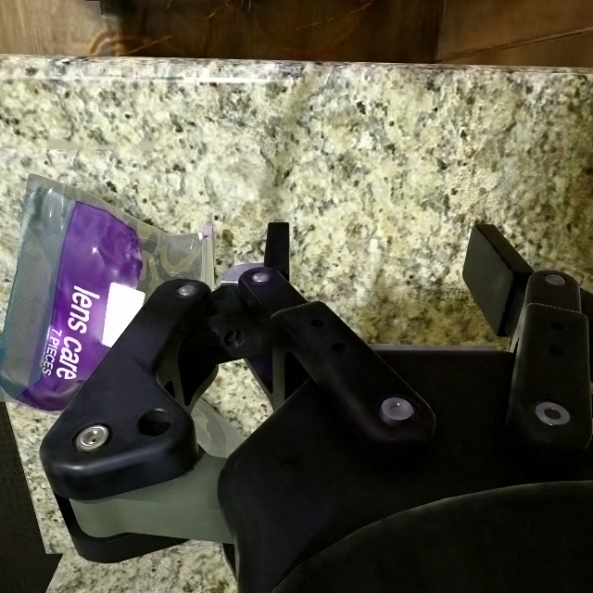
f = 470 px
The surface at (422, 72) lies at roughly thirty-four centimetres from the camera.
The surface at (379, 346) lies at roughly ten centimetres from the camera.
The surface at (249, 74) lies at roughly thirty-four centimetres from the camera.
The surface at (551, 425) lies at roughly seven centimetres from the camera.
The surface at (203, 214) lies at roughly thirty-seven centimetres from the camera.
The surface at (481, 469) lies at roughly seven centimetres from the camera.
The vector from the surface at (422, 72) to the surface at (551, 425) has a length of thirty-three centimetres.
Between the surface at (379, 346) and the surface at (203, 214), the distance is thirty centimetres.
